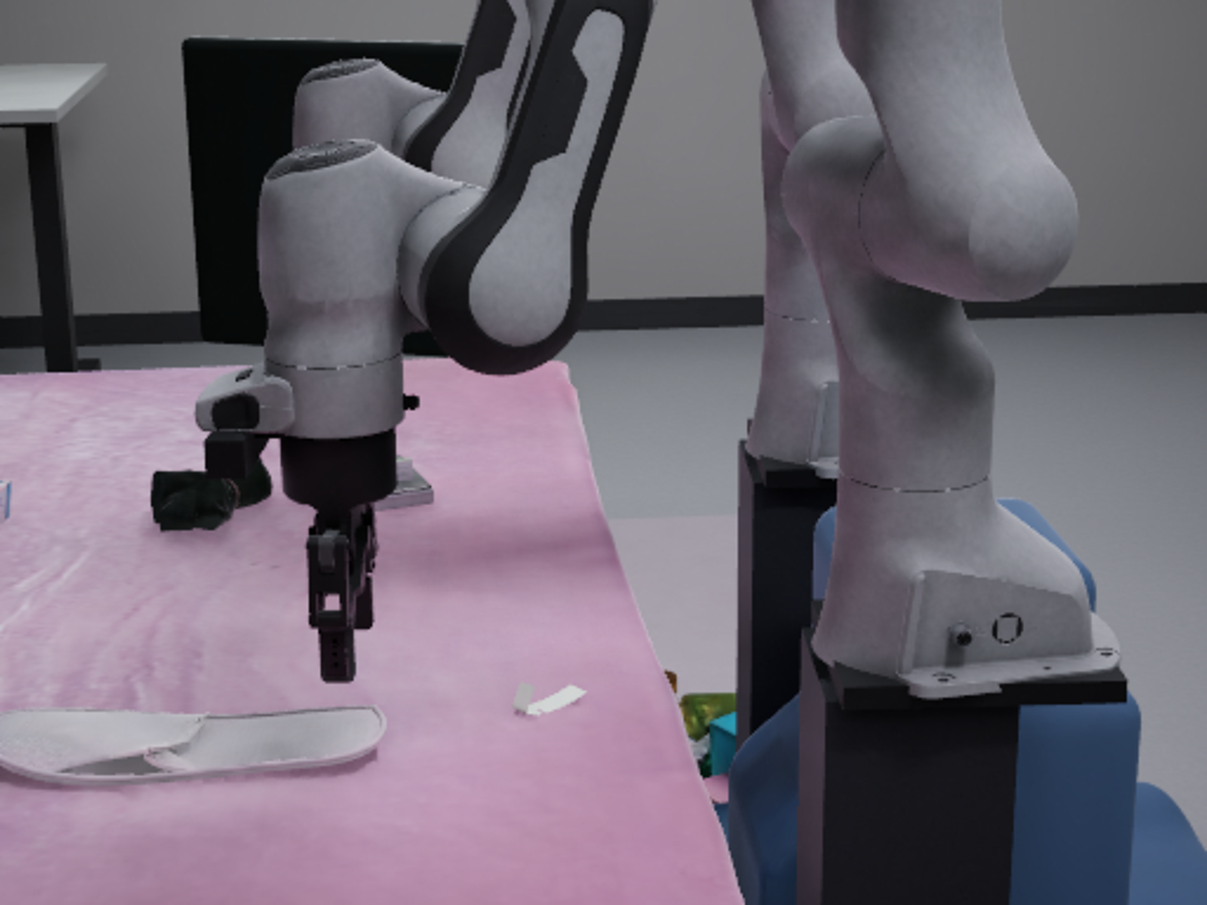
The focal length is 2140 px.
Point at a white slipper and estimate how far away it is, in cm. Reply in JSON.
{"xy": [76, 748], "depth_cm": 141.8}
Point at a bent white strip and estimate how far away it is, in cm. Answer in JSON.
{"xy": [522, 691], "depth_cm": 151.2}
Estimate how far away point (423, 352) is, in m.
3.093
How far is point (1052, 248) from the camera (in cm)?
139.5
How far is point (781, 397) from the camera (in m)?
2.011
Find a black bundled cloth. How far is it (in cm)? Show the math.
Position in the image: (208, 510)
Endpoints: (151, 505), (273, 489)
Apparent span = √((273 - 151)² + (505 - 489)²) = 123 px
Real span ≈ 11.6 cm
Depth = focal length × real span / apparent span = 2140 × 11.6 / 123 = 201.8 cm
